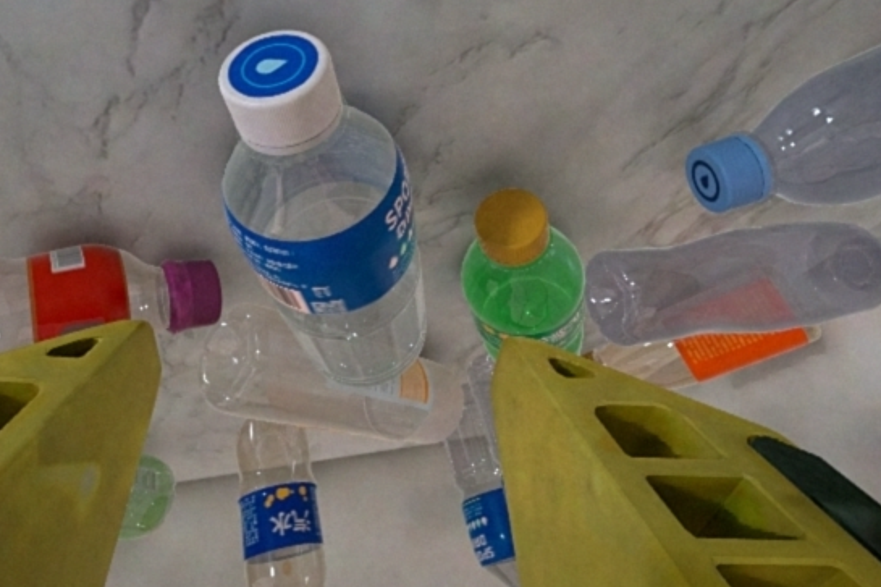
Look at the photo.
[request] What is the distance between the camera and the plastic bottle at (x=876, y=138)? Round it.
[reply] 21 centimeters.
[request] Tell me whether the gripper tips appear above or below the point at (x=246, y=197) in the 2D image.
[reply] Below.
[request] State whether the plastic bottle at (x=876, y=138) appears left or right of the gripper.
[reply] Right.
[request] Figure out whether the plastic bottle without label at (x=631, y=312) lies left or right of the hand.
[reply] Right.
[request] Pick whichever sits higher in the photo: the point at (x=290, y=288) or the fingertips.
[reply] The point at (x=290, y=288).
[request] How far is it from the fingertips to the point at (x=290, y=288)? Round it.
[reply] 9 centimeters.
